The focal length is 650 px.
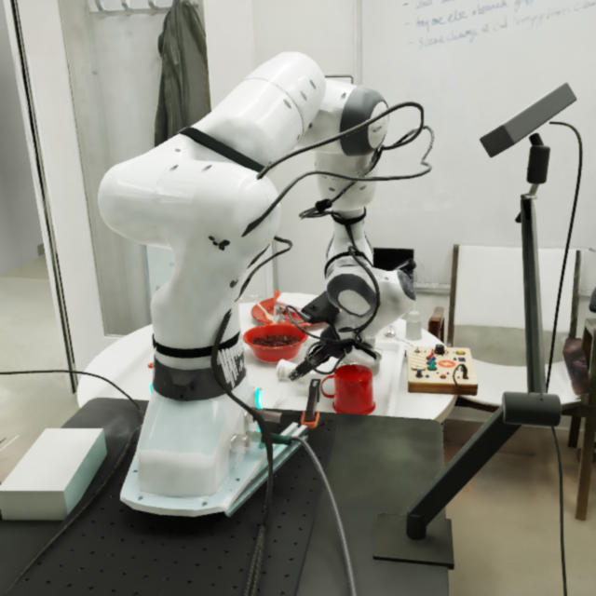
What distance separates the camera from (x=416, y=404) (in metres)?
1.372

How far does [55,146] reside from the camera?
2622mm

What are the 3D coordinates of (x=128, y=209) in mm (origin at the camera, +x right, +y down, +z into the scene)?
(-202, -104, 767)

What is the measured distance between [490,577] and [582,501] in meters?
0.444

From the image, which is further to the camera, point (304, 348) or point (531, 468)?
point (531, 468)

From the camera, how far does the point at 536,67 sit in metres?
2.228

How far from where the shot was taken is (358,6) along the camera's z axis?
2.287 meters

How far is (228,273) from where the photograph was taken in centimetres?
75.2

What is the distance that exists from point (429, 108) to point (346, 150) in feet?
5.011

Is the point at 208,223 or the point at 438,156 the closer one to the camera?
the point at 208,223

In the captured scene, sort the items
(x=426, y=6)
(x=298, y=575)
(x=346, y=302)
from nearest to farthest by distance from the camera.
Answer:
1. (x=298, y=575)
2. (x=346, y=302)
3. (x=426, y=6)

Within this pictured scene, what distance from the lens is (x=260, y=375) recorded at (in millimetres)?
1515

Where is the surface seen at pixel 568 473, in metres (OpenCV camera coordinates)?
(0.984, 0.639, 2.352)

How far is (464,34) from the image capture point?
2.249m

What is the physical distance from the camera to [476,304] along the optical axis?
2442 mm

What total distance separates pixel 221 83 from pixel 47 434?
69.19 inches

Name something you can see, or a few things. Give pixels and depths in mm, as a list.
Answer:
- red bowl (290, 352): 1553 mm
- small white carton (37, 484): 818 mm

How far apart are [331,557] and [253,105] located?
551 mm
